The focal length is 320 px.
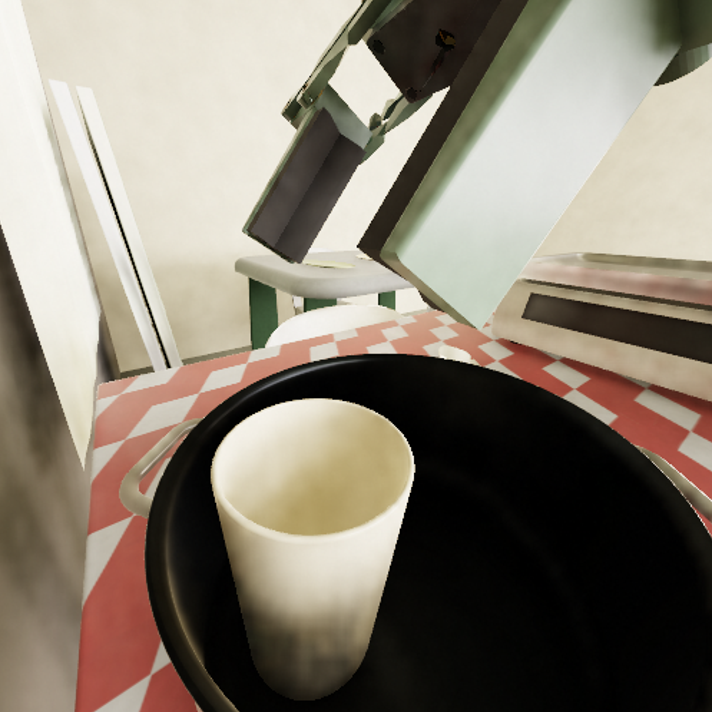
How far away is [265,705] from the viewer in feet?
0.41

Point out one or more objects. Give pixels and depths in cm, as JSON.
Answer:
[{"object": "weighing scale tray", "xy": [691, 282], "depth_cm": 30.2}, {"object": "cream cup", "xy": [315, 592], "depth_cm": 9.2}]

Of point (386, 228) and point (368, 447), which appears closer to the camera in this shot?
point (386, 228)

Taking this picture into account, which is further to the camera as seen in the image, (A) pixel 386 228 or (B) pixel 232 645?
(B) pixel 232 645

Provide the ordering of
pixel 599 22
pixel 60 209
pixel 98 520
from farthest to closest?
1. pixel 60 209
2. pixel 98 520
3. pixel 599 22

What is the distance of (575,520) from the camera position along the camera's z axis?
0.16 metres

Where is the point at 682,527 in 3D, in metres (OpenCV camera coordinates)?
(0.097, 0.049, 0.098)

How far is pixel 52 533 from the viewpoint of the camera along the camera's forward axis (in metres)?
0.41

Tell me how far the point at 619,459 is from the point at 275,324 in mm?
1597

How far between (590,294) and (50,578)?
697 mm

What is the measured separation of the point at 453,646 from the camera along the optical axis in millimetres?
141

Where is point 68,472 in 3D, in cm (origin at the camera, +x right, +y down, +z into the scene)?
(-45.2, 17.6, 52.3)

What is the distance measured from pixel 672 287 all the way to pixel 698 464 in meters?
0.18

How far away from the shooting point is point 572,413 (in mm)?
151

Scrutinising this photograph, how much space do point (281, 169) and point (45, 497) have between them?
1.703 ft

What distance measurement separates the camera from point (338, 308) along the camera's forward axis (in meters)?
0.65

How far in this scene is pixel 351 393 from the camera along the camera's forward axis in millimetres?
212

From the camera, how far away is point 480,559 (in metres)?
0.17
